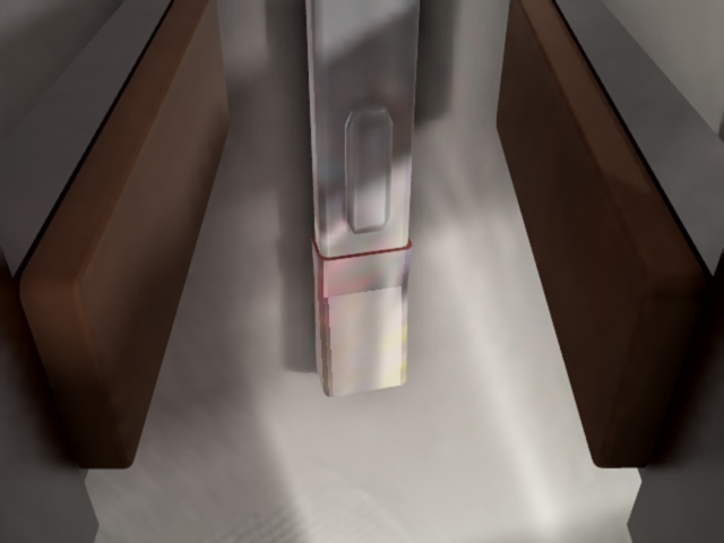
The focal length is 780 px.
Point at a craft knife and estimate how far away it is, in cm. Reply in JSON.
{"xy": [362, 101], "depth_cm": 9.0}
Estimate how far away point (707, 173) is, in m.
0.046
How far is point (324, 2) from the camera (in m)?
0.082
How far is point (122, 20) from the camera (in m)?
0.066
